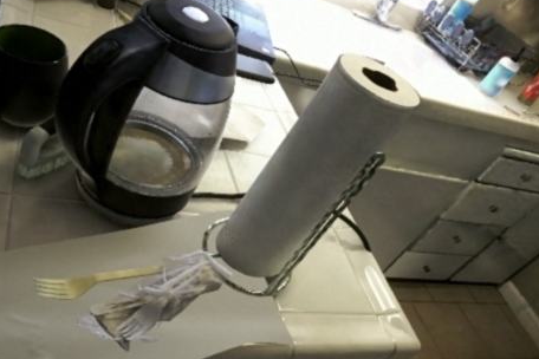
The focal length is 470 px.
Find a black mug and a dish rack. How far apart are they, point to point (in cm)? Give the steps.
Black mug: at (20, 52), depth ≈ 62.9 cm
Dish rack: at (448, 50), depth ≈ 184.7 cm
Difference across the image ≈ 122.4 cm
Depth difference = 184.7 - 62.9 = 121.8 cm
Straight-line distance = sqrt(difference across the image^2 + depth difference^2) = sqrt(122.4^2 + 121.8^2) = 172.7 cm
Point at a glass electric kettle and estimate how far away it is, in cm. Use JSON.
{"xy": [167, 60], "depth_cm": 44.4}
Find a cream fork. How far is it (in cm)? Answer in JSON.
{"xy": [79, 284], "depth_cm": 48.1}
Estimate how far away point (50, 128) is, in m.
0.55
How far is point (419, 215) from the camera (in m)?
1.80
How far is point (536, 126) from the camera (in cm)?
157.3
